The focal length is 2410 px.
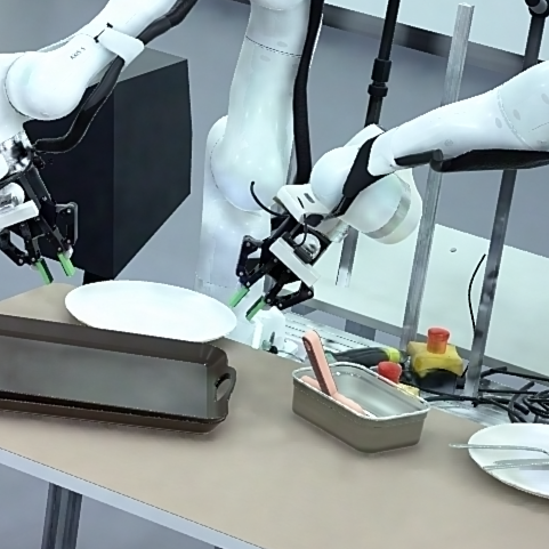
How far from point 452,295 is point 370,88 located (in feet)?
1.415

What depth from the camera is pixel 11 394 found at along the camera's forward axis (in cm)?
317.2

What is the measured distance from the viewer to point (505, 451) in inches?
130.13

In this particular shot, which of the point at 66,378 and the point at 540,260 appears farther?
the point at 540,260

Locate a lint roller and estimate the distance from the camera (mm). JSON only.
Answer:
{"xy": [312, 352], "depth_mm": 3218}

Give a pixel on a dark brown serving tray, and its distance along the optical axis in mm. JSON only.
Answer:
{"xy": [37, 350], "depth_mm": 3393}

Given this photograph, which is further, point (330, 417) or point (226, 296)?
point (226, 296)

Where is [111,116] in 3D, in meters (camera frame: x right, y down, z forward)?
(-0.284, -0.274, 4.188)

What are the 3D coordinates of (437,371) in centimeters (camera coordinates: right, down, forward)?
(26.4, 15.7, 389.7)

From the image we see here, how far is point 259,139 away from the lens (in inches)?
144.50

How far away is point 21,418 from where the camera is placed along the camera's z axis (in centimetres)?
319.1

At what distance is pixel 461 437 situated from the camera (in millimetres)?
3351

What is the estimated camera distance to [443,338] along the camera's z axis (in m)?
3.898

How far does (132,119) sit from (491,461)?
1.242m

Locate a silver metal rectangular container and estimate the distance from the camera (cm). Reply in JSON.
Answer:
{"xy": [394, 427], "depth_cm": 324.4}

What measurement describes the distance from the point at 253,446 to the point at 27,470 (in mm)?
320

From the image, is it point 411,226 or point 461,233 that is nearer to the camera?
point 411,226

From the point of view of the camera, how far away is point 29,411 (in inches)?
125.62

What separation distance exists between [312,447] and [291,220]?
426mm

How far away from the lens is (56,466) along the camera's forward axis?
3.058 meters
